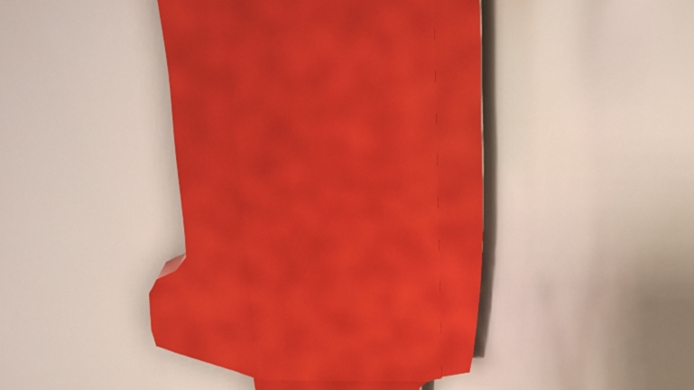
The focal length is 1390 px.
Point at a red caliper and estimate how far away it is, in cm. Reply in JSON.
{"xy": [334, 260], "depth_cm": 12.9}
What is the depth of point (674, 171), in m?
0.130
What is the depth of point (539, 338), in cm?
13.8
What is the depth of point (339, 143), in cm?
12.3
